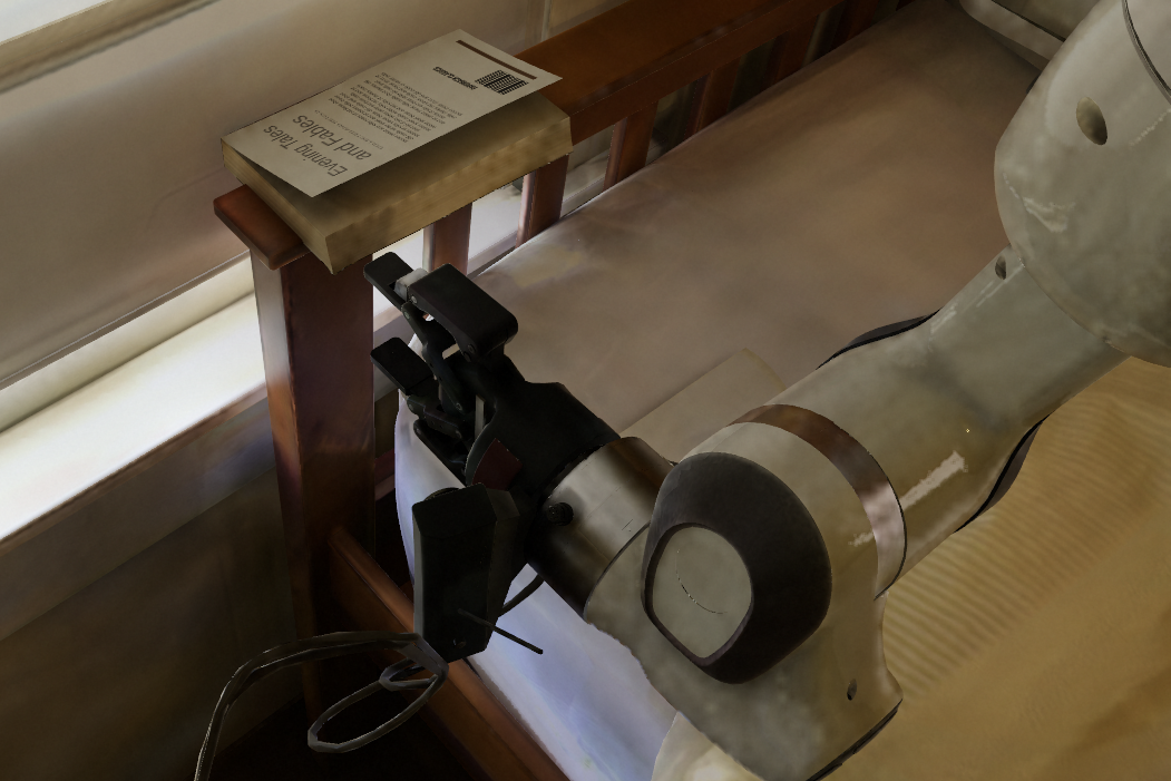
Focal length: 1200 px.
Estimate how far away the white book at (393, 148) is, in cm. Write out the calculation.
Actual size ≈ 20.2 cm
Endpoints: (272, 209), (547, 71)
Size in pixels = √((547 − 272)² + (209 − 71)²) = 308 px
Depth = focal length × actual size ÷ size in pixels = 1200 × 20.2 ÷ 308 = 78.7 cm
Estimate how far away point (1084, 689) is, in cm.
64.9
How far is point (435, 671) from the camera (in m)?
0.623
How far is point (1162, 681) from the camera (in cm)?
67.2
